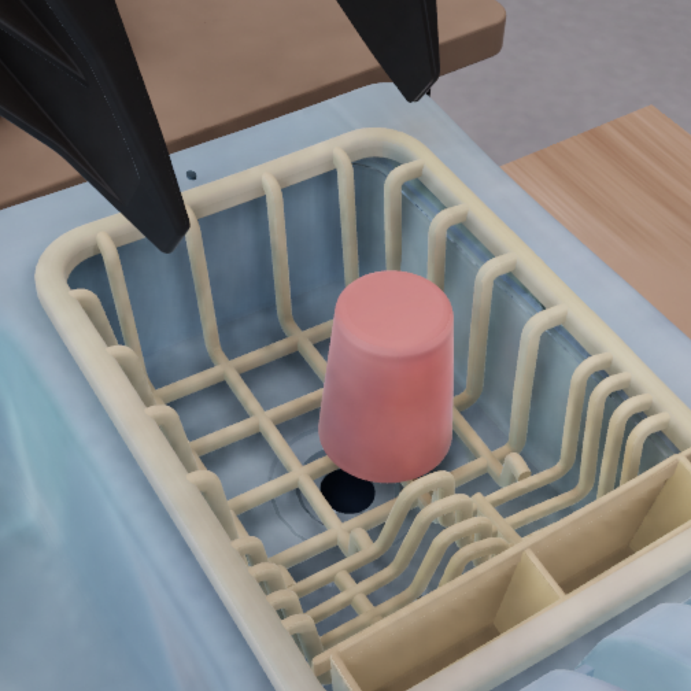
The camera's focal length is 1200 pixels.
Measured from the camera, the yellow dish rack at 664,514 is 31.6 centimeters away.
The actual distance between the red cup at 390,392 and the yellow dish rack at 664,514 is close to 8.3 centimeters.
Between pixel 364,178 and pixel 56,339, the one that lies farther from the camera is pixel 364,178.
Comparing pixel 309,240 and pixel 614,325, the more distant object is pixel 309,240.
